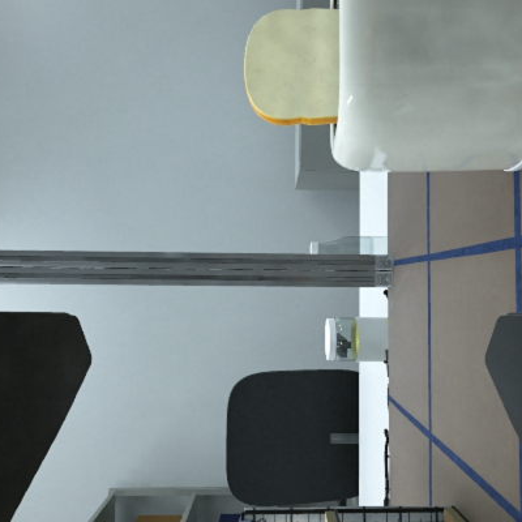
- Straight-line distance, gripper fingertips to the point at [429, 125]? Tell me briefly.
- The gap between the jaw tips and the point at [429, 125] is about 0.286 metres.
